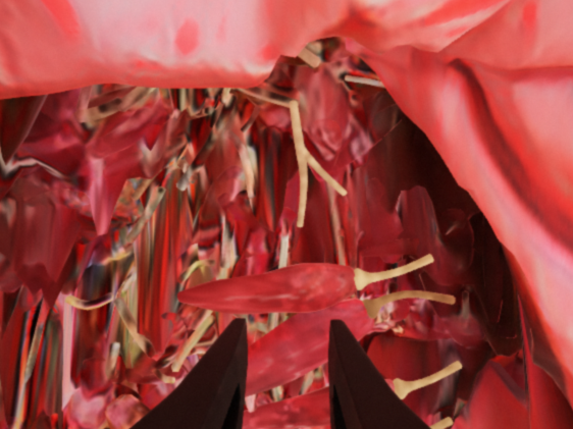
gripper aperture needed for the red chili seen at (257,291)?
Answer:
19mm or so.
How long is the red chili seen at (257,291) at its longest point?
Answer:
Somewhere around 81mm.
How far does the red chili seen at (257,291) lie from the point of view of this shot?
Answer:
I'd say 192mm.
